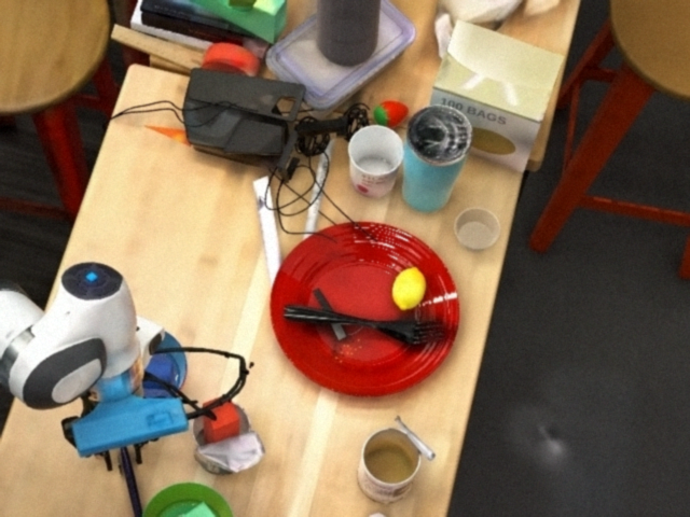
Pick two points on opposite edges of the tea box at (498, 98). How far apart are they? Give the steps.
True size ≈ 15.6 cm
Edge pixels: (436, 77), (544, 115)
Size in pixels = sqrt((544 - 436)^2 + (115 - 77)^2) = 114 px
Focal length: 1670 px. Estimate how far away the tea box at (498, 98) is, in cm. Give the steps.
Depth = focal length * true size / size in pixels = 1670 * 15.6 / 114 = 228.5 cm
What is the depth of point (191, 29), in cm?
243.5
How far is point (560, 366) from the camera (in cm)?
337.3
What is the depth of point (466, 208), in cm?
238.8
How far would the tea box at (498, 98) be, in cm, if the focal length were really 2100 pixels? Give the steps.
Depth = focal length * true size / size in pixels = 2100 * 15.6 / 114 = 287.4 cm
